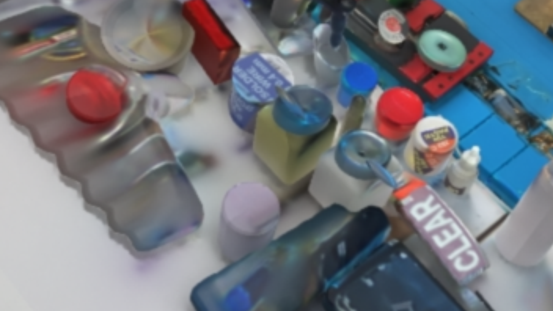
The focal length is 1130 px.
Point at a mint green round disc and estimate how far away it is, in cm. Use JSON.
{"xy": [445, 60], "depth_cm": 96.3}
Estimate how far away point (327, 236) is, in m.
0.87
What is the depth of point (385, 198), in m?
0.91
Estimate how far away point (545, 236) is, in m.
0.85
